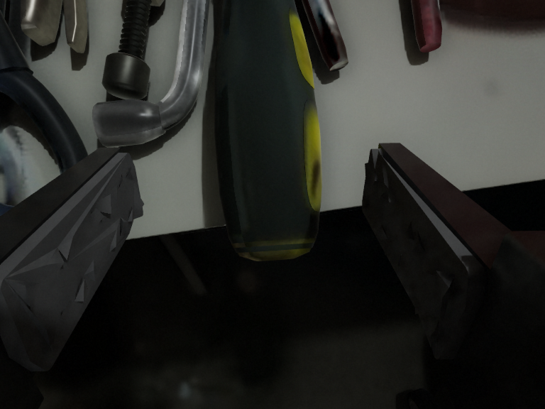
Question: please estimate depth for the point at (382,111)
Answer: 125 mm

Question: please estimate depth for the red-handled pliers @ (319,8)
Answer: 117 mm

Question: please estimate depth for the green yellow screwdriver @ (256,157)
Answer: 89 mm

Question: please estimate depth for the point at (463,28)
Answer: 128 mm

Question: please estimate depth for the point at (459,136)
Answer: 125 mm

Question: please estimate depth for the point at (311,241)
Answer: 96 mm

